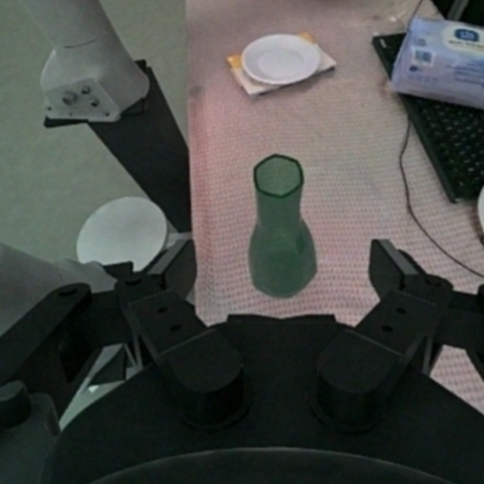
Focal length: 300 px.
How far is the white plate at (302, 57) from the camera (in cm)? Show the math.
True size ~ 17.3 cm
Edge pixels: (242, 59), (319, 59)
Size in pixels = 319 - 242 = 77 px
Depth = focal length * true size / size in pixels = 300 * 17.3 / 77 = 67.4 cm
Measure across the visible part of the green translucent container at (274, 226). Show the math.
True size ~ 6.1 cm
Edge pixels: (253, 226), (308, 226)
Size in pixels = 308 - 253 = 55 px
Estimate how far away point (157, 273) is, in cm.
11.0
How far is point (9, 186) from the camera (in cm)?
146.0
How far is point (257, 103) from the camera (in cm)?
64.3
